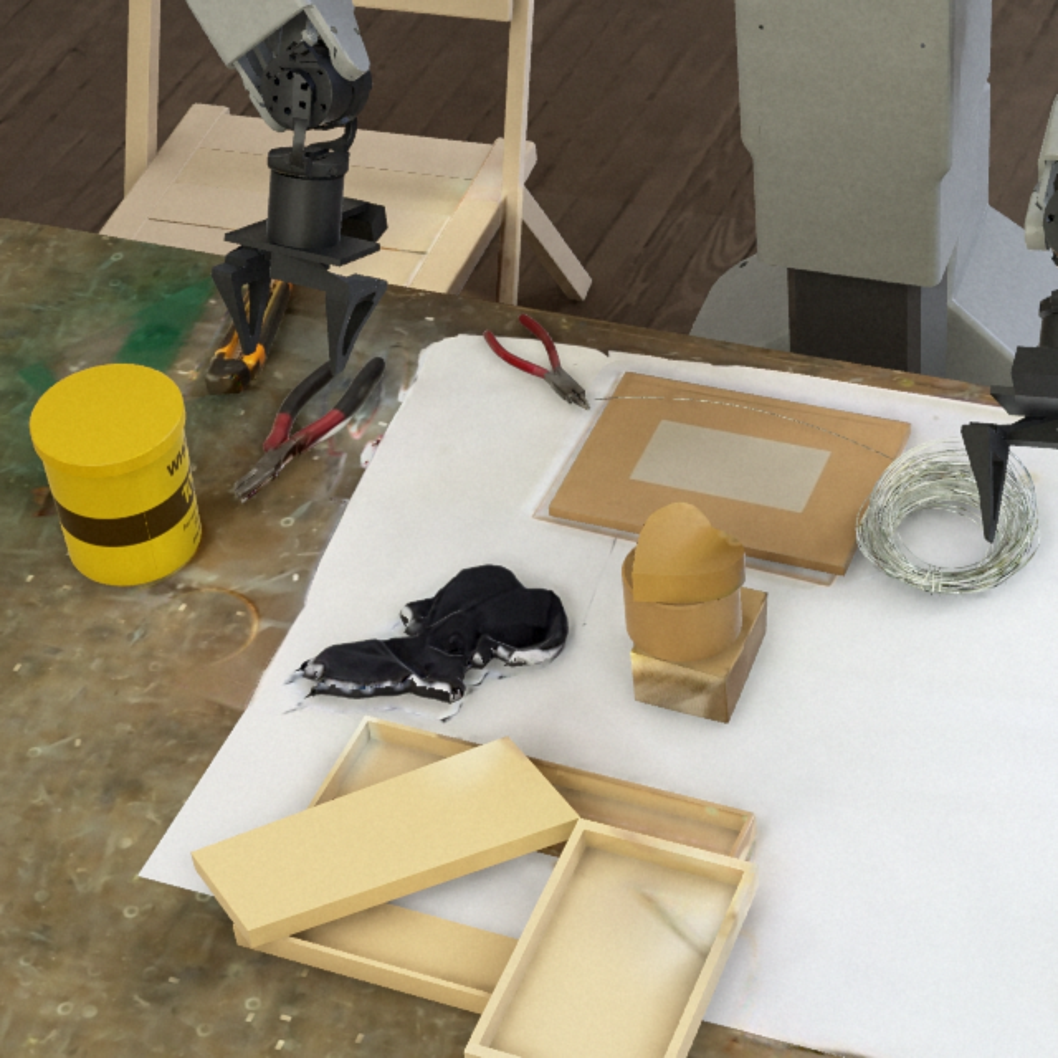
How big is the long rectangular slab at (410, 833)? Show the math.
Actual size ~ 23.3 cm
Edges: (220, 903), (548, 783)
Size in pixels = sqrt((548 - 220)**2 + (903 - 783)**2) = 349 px
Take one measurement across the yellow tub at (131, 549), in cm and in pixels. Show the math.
Actual size ~ 10.2 cm
Edges: (63, 529), (196, 499)
Size in pixels = sqrt((196 - 63)**2 + (529 - 499)**2) = 136 px
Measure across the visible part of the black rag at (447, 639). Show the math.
Actual size ~ 18.4 cm
Edges: (325, 695), (553, 592)
Size in pixels = sqrt((553 - 325)**2 + (695 - 592)**2) = 250 px
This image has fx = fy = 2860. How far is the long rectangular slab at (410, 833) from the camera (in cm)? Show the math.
Distance = focal length * actual size / size in pixels = 2860 * 23.3 / 349 = 190.9 cm
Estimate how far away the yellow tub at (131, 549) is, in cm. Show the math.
Distance = focal length * actual size / size in pixels = 2860 * 10.2 / 136 = 214.5 cm
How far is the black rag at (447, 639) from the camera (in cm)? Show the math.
Distance = focal length * actual size / size in pixels = 2860 * 18.4 / 250 = 210.5 cm
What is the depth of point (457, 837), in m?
1.889
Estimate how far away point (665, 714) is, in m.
2.009
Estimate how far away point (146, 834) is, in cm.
197.1
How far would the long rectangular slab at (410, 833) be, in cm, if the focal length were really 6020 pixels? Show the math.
Distance = focal length * actual size / size in pixels = 6020 * 23.3 / 349 = 401.9 cm
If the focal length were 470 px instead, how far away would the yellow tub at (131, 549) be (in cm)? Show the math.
Distance = focal length * actual size / size in pixels = 470 * 10.2 / 136 = 35.2 cm
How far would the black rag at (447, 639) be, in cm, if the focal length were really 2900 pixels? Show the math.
Distance = focal length * actual size / size in pixels = 2900 * 18.4 / 250 = 213.4 cm
